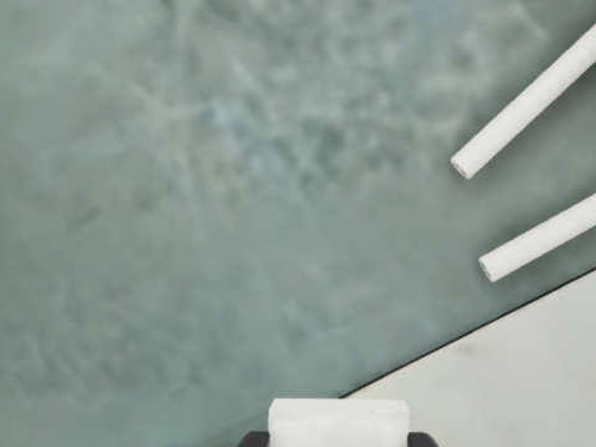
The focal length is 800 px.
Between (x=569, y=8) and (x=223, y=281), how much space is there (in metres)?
0.096

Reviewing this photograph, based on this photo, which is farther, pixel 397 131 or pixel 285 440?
pixel 397 131

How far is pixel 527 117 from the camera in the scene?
0.550ft

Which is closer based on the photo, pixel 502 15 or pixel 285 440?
pixel 285 440

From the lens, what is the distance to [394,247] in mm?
173

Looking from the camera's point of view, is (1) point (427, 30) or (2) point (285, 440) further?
(1) point (427, 30)

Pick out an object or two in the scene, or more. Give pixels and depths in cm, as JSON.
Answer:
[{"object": "long white tube", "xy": [591, 43], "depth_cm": 16.7}]

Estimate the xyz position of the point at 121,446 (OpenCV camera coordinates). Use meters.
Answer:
(-0.038, 0.048, 0.175)

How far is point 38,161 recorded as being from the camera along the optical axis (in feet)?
0.590

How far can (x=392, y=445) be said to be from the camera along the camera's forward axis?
0.103 m

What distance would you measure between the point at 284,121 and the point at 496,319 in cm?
6.3

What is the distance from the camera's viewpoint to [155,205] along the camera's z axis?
0.582ft

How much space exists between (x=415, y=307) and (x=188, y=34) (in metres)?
0.078

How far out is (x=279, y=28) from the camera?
0.178m

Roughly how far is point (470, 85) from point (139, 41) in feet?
0.241

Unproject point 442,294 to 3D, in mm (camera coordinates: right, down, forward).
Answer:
(31, 15, 172)

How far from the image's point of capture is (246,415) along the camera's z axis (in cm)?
17.3

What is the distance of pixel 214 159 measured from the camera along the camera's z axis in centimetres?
17.7
